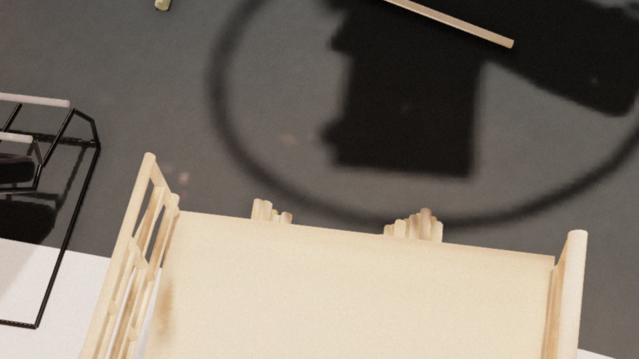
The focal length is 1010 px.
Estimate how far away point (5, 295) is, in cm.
44.8
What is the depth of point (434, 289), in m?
0.353
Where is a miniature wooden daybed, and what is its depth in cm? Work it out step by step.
Position in the image: (526, 299)
Opposite edges: (111, 255), (585, 255)
Apparent span = 585 - 111 = 474 px
Physical span: about 15.2 cm
Depth = focal length * physical span / apparent span = 1010 * 15.2 / 474 = 32.4 cm
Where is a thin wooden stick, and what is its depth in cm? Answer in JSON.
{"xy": [442, 18], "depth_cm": 48.9}
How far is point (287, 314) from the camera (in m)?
0.352
